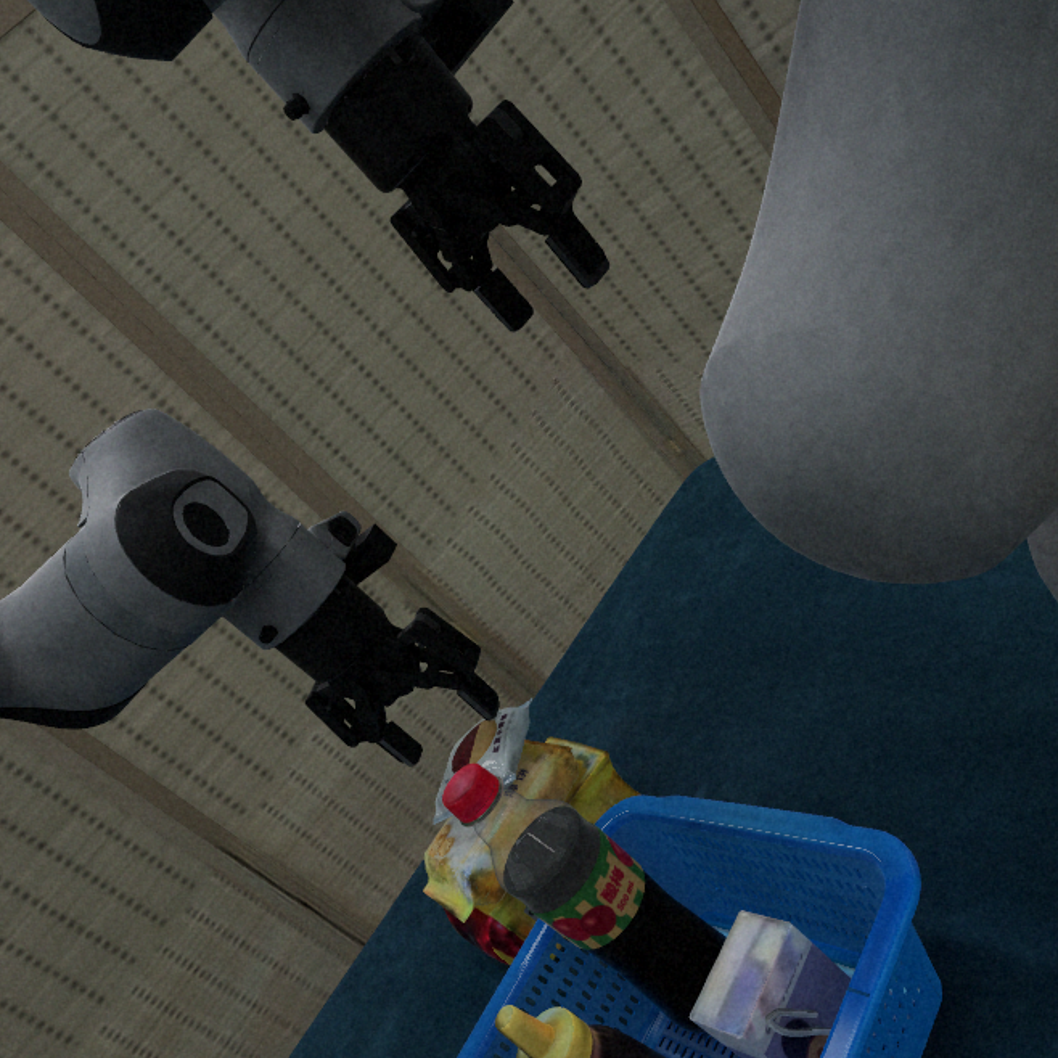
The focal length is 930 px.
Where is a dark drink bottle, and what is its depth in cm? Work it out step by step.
Location: (595, 872)
Edge pixels: (569, 940), (635, 860)
Span in pixels = √((635 − 569)² + (940 − 860)²) = 104 px
Physical span ≈ 5.9 cm
Depth = focal length × physical span ÷ span in pixels = 930 × 5.9 ÷ 104 = 52.8 cm
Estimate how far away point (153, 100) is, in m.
1.235
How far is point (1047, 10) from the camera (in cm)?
17.4
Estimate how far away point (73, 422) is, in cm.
122.9
